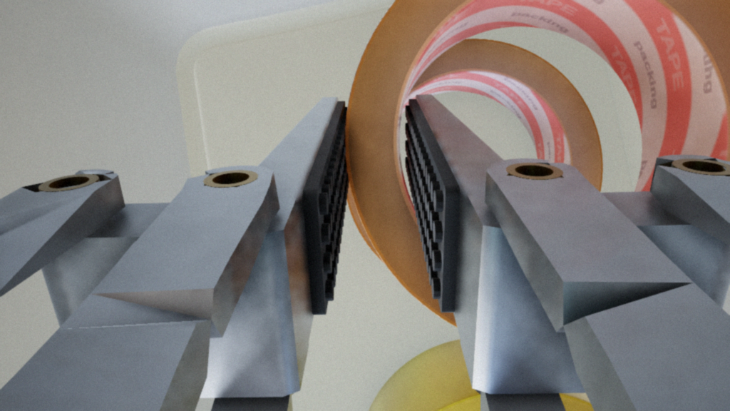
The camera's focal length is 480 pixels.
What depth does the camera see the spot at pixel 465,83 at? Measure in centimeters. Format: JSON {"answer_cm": 20.6}
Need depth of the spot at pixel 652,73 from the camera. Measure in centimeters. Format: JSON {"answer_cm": 13.0}
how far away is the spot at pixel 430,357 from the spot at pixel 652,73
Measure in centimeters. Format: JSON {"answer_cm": 14.1}
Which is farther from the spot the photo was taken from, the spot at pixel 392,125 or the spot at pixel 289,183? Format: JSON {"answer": "spot at pixel 392,125"}
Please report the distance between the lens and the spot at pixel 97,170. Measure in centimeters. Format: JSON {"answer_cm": 5.8}
